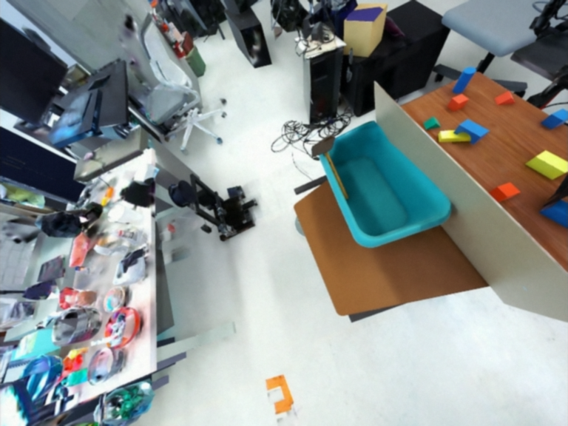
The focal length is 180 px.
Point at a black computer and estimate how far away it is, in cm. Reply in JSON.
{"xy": [325, 47], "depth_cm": 122.8}
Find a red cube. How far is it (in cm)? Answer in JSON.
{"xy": [512, 191], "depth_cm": 42.1}
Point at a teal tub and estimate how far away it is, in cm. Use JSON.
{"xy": [375, 194], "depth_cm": 66.7}
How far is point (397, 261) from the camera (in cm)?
57.4
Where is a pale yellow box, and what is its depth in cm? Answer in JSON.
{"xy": [363, 41], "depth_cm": 119.3}
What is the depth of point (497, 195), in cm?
44.0
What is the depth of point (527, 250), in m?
0.30
